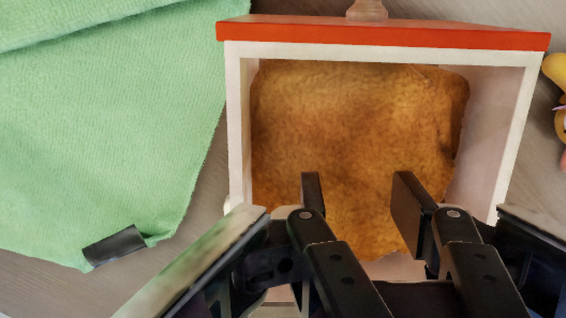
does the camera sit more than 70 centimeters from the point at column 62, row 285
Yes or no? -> No
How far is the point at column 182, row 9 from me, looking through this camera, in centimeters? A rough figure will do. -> 21 centimeters
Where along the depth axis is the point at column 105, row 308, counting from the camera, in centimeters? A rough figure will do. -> 32 centimeters
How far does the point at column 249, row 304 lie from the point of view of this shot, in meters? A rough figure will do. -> 0.12 meters
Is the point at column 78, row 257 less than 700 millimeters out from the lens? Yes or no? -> Yes
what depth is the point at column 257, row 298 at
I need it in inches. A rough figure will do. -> 5 inches
